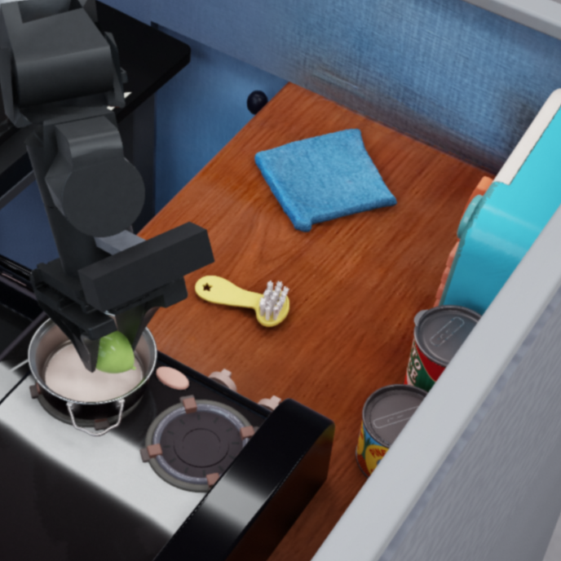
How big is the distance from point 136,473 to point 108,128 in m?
0.298

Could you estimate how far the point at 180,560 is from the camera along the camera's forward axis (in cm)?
108.1

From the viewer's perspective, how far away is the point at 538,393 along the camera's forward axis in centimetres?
114.6

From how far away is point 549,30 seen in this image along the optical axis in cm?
135.1

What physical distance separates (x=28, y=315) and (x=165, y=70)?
383 mm

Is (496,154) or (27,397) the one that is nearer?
(27,397)

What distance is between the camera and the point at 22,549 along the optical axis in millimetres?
1121

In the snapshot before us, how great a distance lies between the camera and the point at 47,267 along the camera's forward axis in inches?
44.82

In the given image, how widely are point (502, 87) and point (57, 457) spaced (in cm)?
56.3

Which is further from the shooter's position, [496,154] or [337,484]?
[496,154]

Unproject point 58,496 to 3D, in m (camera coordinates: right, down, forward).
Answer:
(-0.169, 0.164, 1.155)

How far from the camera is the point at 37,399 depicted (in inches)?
47.76

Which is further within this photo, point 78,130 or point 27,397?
point 27,397

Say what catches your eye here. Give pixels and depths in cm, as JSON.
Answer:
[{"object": "blue cloth", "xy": [349, 174], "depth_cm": 148.0}, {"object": "yellow brush", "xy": [271, 303], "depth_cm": 133.6}]

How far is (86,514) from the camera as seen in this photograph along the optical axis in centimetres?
114.5

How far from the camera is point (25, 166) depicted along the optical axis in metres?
1.474

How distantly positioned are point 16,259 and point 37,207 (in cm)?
13.0

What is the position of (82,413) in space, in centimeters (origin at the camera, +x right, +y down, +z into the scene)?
(-15.4, 10.3, 118.5)
